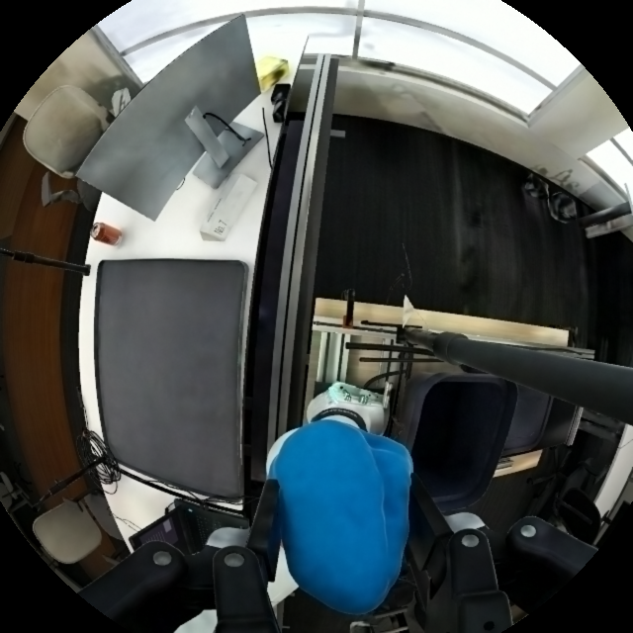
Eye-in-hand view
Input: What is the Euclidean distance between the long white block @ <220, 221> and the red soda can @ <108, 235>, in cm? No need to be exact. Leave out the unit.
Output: 42
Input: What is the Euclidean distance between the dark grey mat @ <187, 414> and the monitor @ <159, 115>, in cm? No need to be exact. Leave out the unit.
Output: 83
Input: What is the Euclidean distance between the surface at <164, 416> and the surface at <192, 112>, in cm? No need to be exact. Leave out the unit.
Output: 90
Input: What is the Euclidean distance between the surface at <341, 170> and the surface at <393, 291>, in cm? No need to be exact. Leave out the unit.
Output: 83
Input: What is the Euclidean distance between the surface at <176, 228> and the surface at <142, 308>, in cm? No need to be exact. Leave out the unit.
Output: 28
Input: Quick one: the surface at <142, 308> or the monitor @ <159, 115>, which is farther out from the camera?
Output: surface at <142, 308>
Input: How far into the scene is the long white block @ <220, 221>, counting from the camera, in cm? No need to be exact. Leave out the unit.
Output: 66
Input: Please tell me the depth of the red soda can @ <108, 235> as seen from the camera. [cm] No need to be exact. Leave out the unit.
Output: 61
